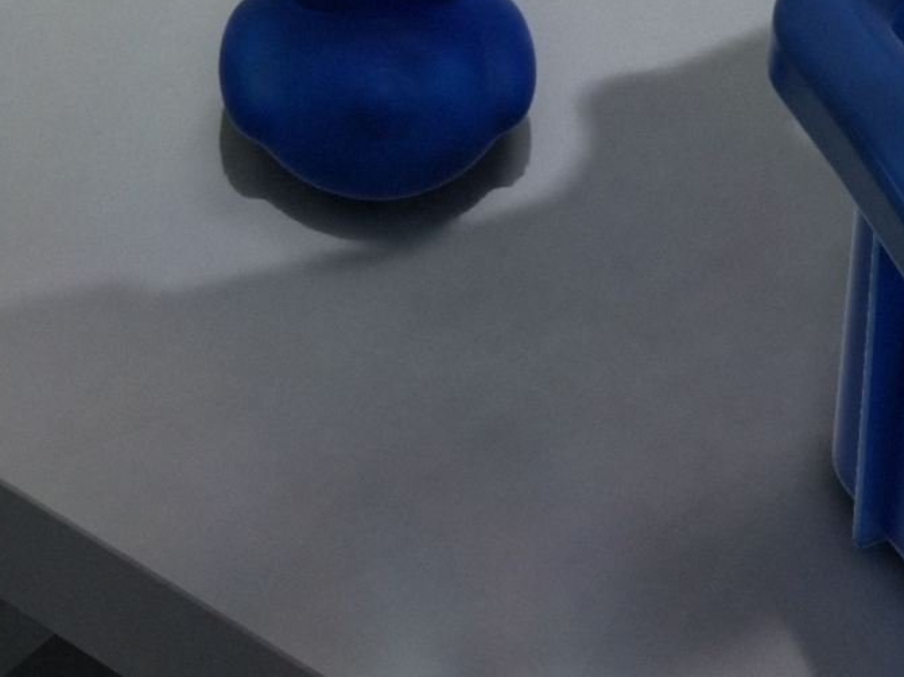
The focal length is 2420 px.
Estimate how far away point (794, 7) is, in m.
0.270
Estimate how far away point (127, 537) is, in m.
0.307
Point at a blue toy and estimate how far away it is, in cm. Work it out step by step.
Position in the image: (348, 76)
Edges: (219, 51), (534, 51)
Size in the image = 534 - 219 = 315 px
True size ≈ 4.7 cm
Depth = focal length × true size / size in the image = 2420 × 4.7 / 315 = 36.1 cm
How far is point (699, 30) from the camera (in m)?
0.393
